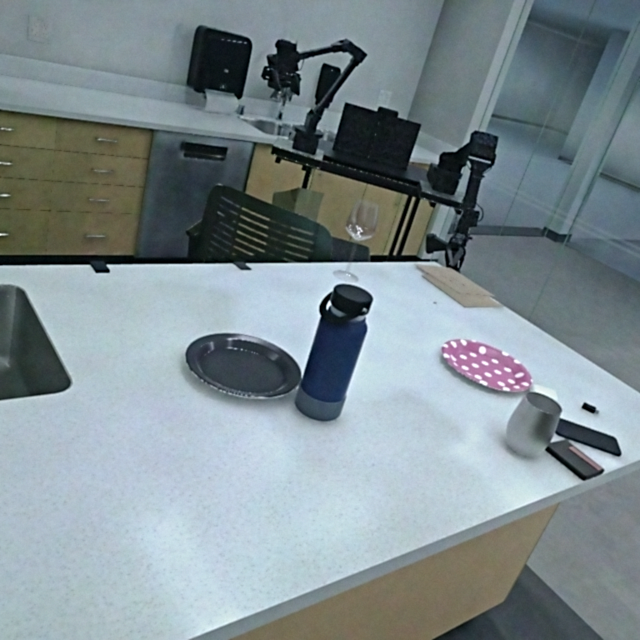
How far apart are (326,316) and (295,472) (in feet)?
0.87

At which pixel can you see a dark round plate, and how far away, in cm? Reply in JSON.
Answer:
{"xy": [210, 355], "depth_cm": 126.0}

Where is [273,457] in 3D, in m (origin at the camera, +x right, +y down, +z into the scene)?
(-0.075, 0.224, 1.038)

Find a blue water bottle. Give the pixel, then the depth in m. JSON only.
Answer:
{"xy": [329, 382], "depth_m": 1.124}

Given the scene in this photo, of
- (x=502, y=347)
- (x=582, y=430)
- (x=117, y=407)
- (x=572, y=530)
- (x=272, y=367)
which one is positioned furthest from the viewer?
(x=572, y=530)

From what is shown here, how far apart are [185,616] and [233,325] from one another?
0.74 m

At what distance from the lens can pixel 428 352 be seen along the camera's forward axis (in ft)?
5.06

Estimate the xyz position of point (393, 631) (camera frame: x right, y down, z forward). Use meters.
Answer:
(0.185, 0.782, 1.606)

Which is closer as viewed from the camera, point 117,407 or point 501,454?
point 117,407

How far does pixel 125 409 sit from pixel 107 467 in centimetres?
14.2

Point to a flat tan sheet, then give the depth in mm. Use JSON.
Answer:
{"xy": [445, 273], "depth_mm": 2083}

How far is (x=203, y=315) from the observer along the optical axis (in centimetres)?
140.6

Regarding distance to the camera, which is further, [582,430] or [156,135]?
[156,135]

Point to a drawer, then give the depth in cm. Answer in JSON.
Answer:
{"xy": [117, 135], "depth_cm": 315.3}

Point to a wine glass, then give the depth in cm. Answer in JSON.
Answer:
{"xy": [360, 226], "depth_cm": 173.2}

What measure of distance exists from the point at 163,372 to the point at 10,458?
333 mm

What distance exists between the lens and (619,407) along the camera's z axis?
60.99 inches

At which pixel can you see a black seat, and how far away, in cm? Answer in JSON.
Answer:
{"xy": [208, 222], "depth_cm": 206.9}

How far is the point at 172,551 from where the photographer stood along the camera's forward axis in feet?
2.69

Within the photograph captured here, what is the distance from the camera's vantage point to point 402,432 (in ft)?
3.95

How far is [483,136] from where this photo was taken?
2.27m

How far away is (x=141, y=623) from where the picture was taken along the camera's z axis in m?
0.72

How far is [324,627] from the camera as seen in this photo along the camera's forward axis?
1372mm
